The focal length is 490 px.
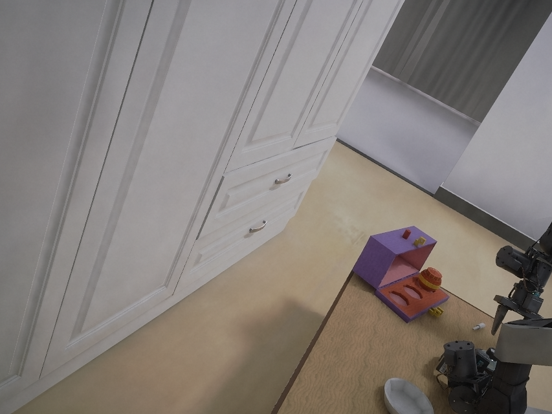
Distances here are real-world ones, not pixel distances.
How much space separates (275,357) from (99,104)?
3.003 ft

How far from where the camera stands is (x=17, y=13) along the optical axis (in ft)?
1.555

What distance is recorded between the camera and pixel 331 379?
91.2 cm

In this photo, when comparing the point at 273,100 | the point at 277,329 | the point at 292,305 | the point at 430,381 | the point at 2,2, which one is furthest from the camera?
the point at 292,305

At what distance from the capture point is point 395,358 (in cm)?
104.9

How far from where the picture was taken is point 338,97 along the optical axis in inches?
61.62

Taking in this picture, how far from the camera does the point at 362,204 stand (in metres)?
2.614

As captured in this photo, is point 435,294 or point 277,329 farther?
point 277,329

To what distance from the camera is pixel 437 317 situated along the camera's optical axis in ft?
4.201

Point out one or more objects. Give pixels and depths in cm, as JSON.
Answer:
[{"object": "white cabinet door", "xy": [291, 60], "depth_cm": 108.3}, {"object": "white drawer", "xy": [239, 189], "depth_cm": 124.3}, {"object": "box", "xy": [373, 265], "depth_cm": 124.0}]

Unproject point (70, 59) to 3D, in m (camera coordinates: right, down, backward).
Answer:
(-0.230, -0.165, -0.559)

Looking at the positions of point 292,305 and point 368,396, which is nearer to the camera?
point 368,396

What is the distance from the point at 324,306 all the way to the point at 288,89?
2.592 feet

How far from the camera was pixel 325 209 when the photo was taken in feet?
7.716

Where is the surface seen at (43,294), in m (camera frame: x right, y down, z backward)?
(-0.359, 0.134, -0.770)

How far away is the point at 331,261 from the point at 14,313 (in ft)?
4.408

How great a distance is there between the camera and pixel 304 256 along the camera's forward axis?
1881mm

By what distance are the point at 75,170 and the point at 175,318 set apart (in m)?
0.725
